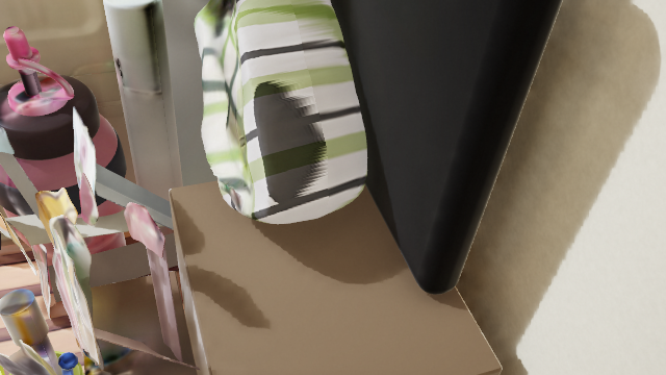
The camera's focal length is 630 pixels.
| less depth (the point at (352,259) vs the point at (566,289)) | the point at (566,289) |
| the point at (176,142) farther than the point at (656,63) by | 27.1 centimeters |
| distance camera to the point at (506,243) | 35.9 centimeters |
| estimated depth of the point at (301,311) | 34.5 centimeters |
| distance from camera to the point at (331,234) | 38.8 centimeters |
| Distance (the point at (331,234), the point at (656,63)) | 20.9 centimeters |
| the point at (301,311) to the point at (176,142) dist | 22.3 centimeters |
